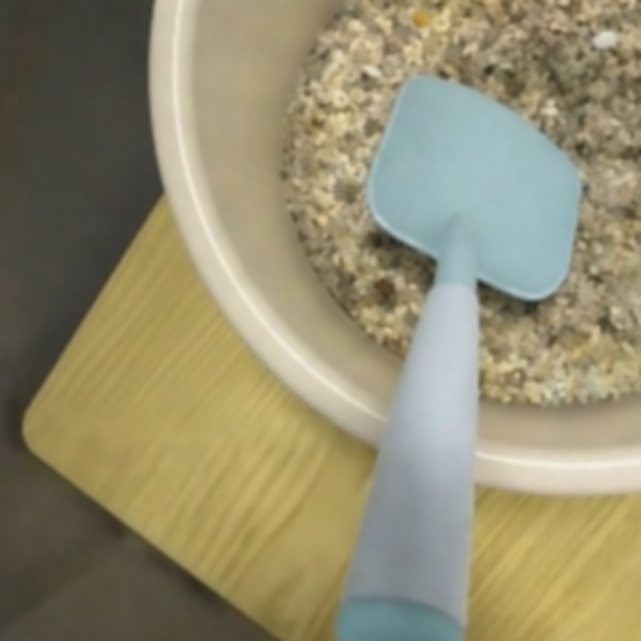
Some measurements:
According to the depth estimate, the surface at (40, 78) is 27.4 cm from the camera.
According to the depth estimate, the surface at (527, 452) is 15.8 cm from the camera.
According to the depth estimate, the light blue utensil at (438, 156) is 22.1 cm from the camera.
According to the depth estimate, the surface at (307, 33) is 24.9 cm from the camera.
